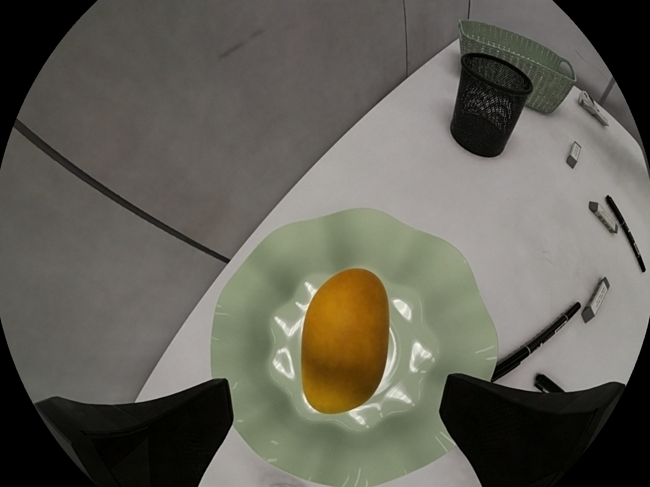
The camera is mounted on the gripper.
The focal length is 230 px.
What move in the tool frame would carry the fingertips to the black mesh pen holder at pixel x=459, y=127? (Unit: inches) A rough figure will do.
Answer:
The TCP reaches the black mesh pen holder at pixel x=459, y=127 after a tool-frame translation of 6 inches to the right, 8 inches up and 5 inches forward.
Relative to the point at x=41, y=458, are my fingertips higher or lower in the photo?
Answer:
In the photo, the fingertips appear higher than the point at x=41, y=458.
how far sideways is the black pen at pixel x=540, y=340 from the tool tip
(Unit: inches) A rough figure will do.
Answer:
That's 8 inches to the right.
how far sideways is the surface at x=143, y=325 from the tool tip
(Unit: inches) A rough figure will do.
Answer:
That's 8 inches to the left.
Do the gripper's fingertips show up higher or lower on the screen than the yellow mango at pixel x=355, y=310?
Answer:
The gripper's fingertips are lower in the 2D image.
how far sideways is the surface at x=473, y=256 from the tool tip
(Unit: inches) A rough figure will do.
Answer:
That's 5 inches to the right.
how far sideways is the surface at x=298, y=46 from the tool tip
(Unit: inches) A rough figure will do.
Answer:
That's 1 inch to the left.
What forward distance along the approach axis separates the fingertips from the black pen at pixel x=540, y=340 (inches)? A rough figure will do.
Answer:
2 inches ahead.
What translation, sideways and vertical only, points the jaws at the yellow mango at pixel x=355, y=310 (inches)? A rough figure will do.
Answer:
1 inch to the right and 1 inch up, roughly.
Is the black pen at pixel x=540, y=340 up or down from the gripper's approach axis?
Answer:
In gripper coordinates, the vertical direction toward the black pen at pixel x=540, y=340 is down.
